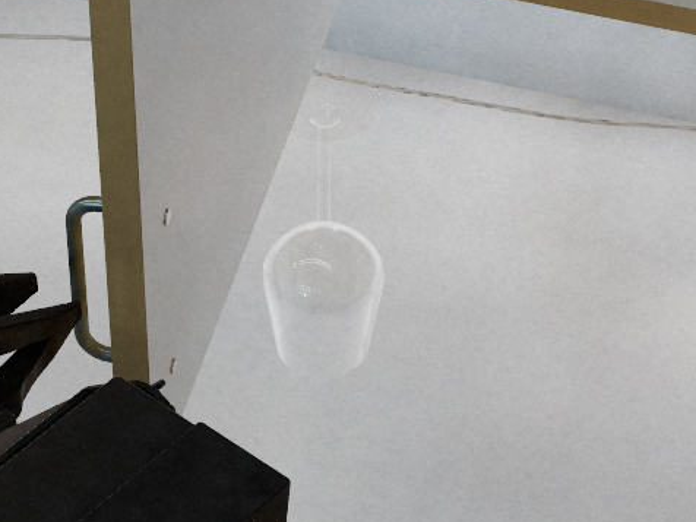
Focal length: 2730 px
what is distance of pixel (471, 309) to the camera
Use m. The camera depth at pixel (471, 309) is 1.96 m.
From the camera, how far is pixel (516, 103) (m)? The camera's distance to pixel (516, 103) comes out to 2.14 m.
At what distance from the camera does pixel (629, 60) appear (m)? In this image, the depth of pixel (629, 60) is roughly 2.10 m.
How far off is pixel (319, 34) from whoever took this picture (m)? Looking through the camera, pixel (319, 34) is about 1.63 m away.
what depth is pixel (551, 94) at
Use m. Along the camera's viewing axis, pixel (551, 94) is 2.14 m out.
